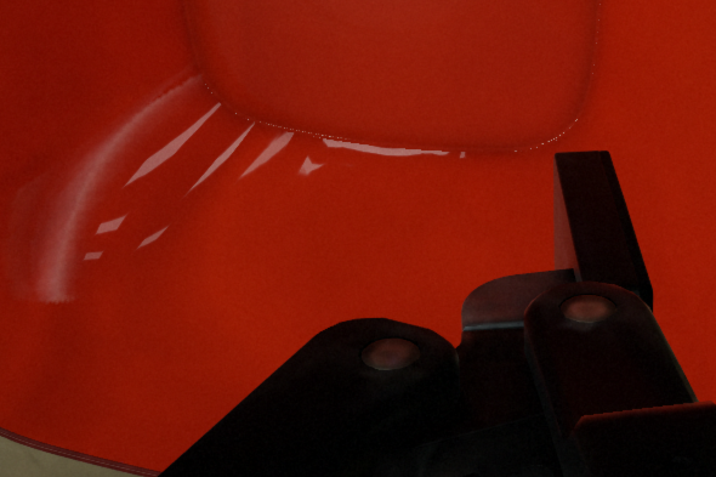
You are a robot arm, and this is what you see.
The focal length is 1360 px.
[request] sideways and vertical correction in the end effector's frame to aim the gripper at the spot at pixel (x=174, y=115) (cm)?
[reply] Left 10.0 cm and down 5.0 cm.
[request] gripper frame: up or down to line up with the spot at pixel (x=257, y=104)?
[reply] Down.
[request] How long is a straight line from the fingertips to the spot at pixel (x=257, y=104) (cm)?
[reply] 19.0 cm.
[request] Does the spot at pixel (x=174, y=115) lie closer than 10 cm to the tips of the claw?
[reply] No.
